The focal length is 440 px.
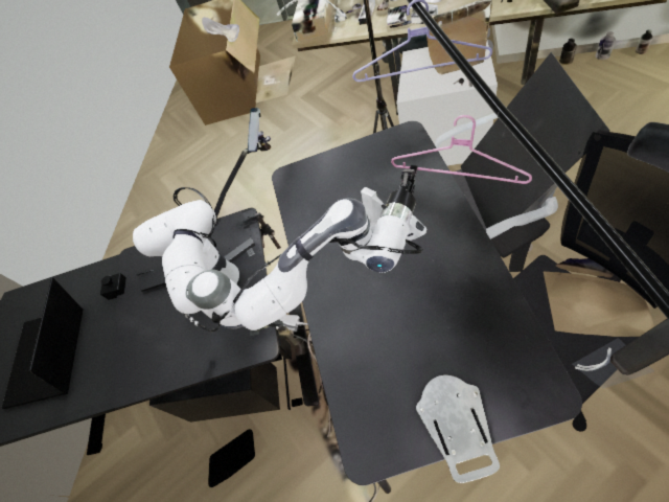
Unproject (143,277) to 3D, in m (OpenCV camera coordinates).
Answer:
(-0.742, 0.104, 1.706)

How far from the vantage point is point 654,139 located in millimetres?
1181

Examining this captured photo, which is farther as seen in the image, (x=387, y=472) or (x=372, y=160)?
(x=372, y=160)

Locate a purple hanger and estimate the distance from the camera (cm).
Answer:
[427, 32], 115.2 cm

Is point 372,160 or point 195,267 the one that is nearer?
point 195,267

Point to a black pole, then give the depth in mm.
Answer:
(612, 242), 658 mm

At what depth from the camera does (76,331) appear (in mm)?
1661

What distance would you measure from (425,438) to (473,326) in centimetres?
37.4

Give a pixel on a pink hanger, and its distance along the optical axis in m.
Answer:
(454, 139), 1.152 m

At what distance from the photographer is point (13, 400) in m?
1.56

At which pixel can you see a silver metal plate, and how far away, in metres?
(458, 443), 1.213 metres

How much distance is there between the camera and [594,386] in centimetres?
152.1

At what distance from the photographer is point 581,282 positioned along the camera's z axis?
1685mm

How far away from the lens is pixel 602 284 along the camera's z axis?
166.0 centimetres

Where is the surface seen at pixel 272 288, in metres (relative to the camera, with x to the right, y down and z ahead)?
(-0.156, 0.093, 1.097)

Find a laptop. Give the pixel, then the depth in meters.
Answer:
(46, 362), 1.433 meters

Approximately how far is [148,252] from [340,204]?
0.63m

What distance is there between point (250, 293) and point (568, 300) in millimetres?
1202

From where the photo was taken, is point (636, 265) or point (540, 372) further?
point (540, 372)

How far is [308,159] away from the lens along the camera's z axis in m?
1.95

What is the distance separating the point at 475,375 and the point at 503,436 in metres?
0.18

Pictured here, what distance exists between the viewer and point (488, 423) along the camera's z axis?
1.24 m
